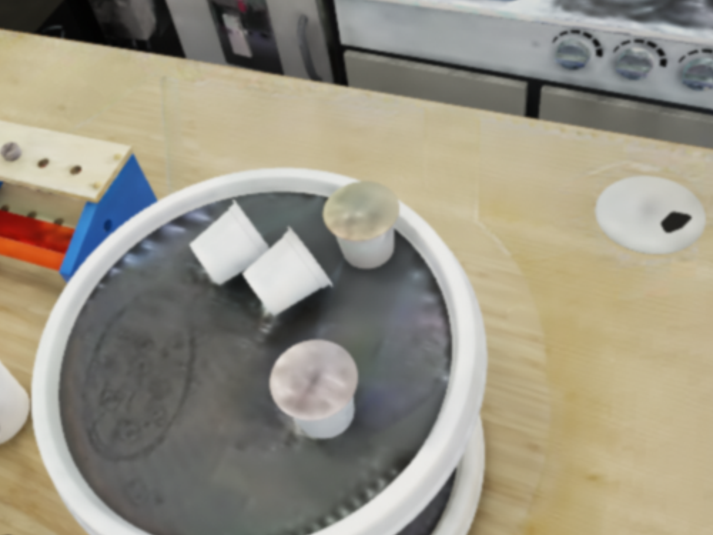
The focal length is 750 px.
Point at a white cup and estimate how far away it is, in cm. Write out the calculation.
Pixel: (318, 400)
Edges: (285, 351), (352, 418)
Span in the image = sqrt((352 - 285)^2 + (418 - 351)^2) = 95 px
Real span: about 5.7 cm
Depth = focal length * real span / span in the image = 750 * 5.7 / 95 = 45.0 cm
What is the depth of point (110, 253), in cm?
57.4
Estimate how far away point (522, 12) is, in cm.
89.3
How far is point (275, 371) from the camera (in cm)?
44.3
